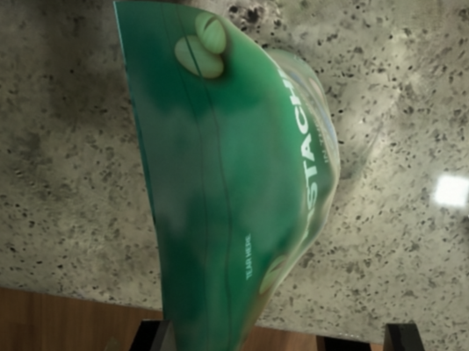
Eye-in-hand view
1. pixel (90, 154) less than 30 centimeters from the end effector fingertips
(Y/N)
Y
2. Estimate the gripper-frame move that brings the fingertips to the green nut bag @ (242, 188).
Left 1.1 centimeters; up 3.3 centimeters; forward 2.6 centimeters
